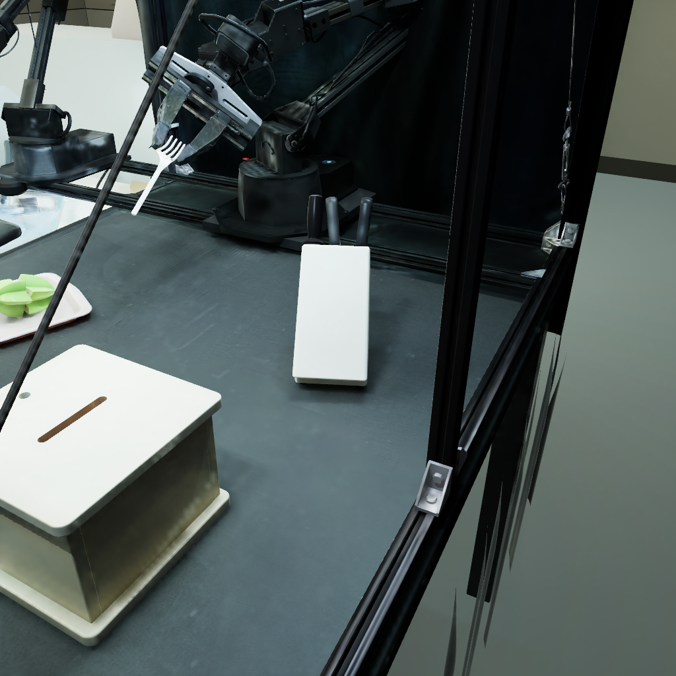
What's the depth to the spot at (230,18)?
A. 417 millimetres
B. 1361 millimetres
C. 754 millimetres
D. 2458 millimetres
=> C
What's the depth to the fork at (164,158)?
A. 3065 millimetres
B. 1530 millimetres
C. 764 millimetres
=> C
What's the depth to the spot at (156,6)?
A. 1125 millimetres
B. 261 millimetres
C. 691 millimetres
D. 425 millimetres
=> A
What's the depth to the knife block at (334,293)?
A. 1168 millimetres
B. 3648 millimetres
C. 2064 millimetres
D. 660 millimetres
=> D
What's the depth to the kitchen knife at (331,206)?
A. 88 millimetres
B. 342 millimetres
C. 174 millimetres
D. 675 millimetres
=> D
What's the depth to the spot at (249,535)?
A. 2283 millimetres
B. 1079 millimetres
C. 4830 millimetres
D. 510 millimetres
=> D
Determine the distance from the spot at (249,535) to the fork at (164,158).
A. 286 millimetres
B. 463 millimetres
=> B
